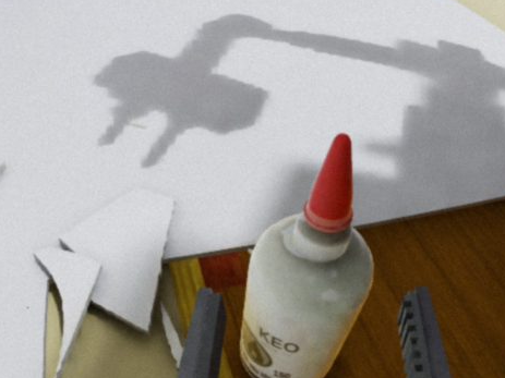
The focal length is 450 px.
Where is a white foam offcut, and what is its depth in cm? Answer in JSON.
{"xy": [127, 292], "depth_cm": 24.8}
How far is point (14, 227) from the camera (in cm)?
27.6
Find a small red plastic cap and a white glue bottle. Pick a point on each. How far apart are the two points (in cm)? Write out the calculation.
Small red plastic cap: at (331, 183), depth ≈ 15.0 cm
White glue bottle: at (277, 312), depth ≈ 17.2 cm
Offset across the image ≈ 5.4 cm
Depth offset = 17.2 - 15.0 = 2.2 cm
Total distance = √(offset across the image² + depth offset²) = √(5.4² + 2.2²) = 5.8 cm
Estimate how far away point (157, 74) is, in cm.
46.3
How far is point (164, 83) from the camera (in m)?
0.450
